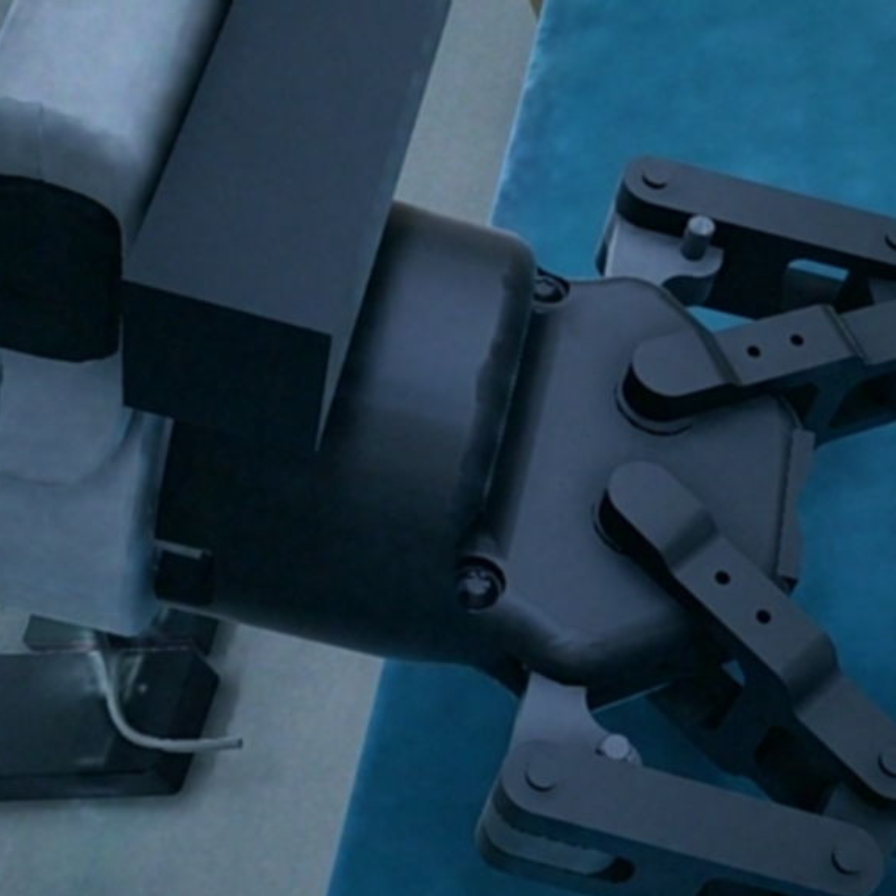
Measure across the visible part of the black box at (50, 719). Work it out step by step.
Physical size ≈ 12.1 cm
Edges: (48, 652), (53, 800)
Size in pixels = sqrt((53 - 48)^2 + (800 - 652)^2) = 148 px
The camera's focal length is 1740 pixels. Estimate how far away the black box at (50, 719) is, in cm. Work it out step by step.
Distance from the camera = focal length * physical size / size in pixels = 1740 * 12.1 / 148 = 142.3 cm
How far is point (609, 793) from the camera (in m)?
0.256
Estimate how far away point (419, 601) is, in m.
0.269
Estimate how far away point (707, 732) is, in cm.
29.2
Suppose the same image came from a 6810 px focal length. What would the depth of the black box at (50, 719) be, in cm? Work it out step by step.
Distance from the camera = focal length * physical size / size in pixels = 6810 * 12.1 / 148 = 556.8 cm
